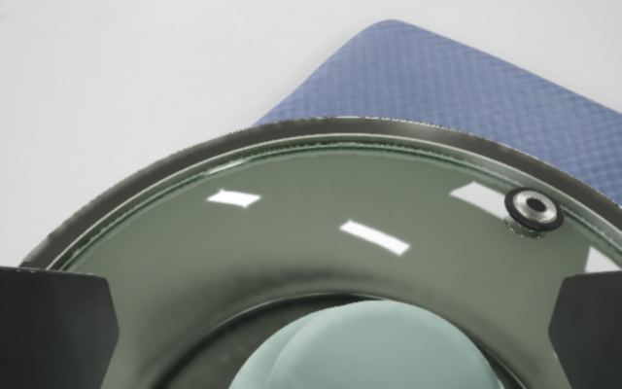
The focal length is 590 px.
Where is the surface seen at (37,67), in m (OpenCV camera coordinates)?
(-0.149, -0.069, 0.322)

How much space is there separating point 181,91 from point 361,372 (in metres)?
0.26

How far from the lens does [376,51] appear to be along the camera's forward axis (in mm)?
307

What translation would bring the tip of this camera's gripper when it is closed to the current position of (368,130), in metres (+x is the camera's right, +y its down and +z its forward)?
(0.011, -0.032, 0.061)

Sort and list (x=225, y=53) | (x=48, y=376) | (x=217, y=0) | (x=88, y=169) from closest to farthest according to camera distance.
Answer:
1. (x=48, y=376)
2. (x=88, y=169)
3. (x=225, y=53)
4. (x=217, y=0)

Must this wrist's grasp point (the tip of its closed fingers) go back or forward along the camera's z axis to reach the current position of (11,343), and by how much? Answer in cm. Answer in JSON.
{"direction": "back", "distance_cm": 2.9}

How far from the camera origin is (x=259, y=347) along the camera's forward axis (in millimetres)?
103

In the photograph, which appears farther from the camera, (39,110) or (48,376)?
(39,110)

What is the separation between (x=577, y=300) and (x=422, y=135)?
2.91 inches

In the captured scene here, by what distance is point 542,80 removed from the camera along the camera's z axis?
0.30 meters

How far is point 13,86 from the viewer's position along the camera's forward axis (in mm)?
314

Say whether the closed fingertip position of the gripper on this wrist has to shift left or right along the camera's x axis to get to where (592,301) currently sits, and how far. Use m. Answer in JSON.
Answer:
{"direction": "right", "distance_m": 0.033}

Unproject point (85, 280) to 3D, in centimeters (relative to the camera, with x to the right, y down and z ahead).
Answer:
(-2.9, 1.1, 7.7)

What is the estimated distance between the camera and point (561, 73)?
319 millimetres

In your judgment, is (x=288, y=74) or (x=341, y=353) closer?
(x=341, y=353)

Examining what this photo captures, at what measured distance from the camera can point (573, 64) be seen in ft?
1.06

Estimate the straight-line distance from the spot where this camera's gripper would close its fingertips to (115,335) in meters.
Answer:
0.03

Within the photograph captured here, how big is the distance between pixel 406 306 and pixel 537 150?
0.700ft

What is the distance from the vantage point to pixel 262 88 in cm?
31.3

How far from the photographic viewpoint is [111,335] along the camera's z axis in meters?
0.09

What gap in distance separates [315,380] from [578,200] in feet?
0.30

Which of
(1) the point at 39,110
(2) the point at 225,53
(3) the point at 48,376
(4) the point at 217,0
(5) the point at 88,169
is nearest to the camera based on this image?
(3) the point at 48,376

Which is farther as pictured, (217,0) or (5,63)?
(217,0)

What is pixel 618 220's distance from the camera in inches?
5.26

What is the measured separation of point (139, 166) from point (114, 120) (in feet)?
0.11

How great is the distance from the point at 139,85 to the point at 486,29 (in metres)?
0.20

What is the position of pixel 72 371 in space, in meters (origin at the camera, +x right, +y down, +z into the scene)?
(-0.029, 0.022, 0.073)
